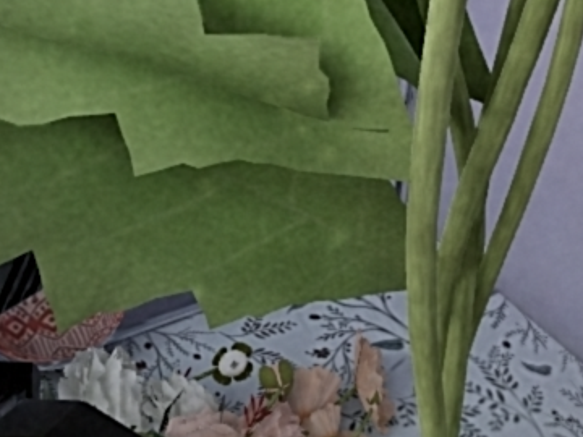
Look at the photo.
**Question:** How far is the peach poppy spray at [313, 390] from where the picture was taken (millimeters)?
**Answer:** approximately 703 mm

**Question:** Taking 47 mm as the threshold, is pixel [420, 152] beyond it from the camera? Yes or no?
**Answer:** yes

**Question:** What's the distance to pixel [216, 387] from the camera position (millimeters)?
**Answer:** approximately 767 mm

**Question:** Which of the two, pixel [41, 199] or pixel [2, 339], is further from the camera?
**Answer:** pixel [2, 339]

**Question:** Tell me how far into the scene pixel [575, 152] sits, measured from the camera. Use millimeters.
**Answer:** approximately 727 mm

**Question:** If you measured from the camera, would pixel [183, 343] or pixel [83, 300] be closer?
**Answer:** pixel [83, 300]

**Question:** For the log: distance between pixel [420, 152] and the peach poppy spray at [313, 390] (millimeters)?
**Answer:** approximately 619 mm

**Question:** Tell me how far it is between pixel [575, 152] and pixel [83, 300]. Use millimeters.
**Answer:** approximately 681 mm

